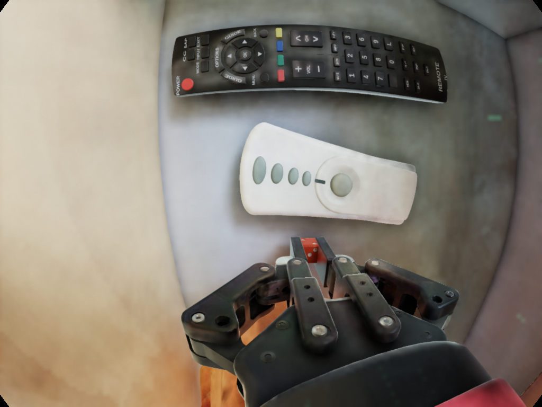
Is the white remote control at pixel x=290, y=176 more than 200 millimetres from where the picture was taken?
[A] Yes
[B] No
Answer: B
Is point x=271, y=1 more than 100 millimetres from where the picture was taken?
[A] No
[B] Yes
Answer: B
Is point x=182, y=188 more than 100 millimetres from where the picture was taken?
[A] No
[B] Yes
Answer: B
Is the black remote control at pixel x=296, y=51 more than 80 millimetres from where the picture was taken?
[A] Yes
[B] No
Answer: A
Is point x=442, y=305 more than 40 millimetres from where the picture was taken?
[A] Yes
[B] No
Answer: A
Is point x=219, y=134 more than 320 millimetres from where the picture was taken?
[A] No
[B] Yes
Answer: A
